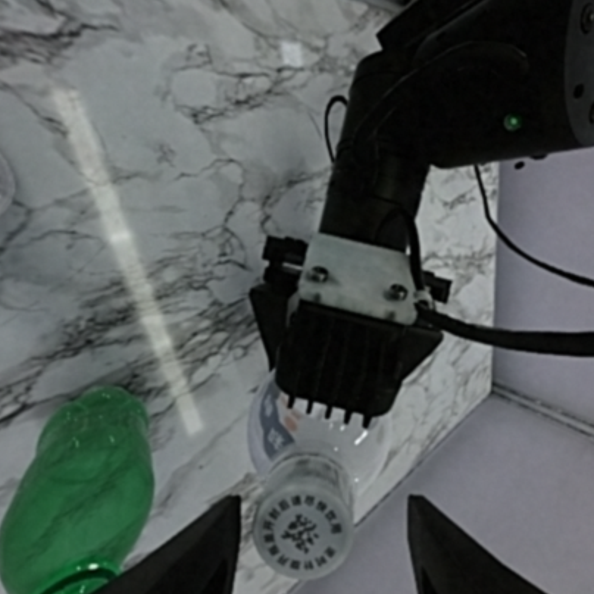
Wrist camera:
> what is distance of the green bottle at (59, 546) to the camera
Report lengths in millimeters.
140
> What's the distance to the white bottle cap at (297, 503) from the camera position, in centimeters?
8.0
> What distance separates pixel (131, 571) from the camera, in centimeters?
5.5
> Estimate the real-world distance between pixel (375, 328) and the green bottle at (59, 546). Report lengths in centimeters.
16.6
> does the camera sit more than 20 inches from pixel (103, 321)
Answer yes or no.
no
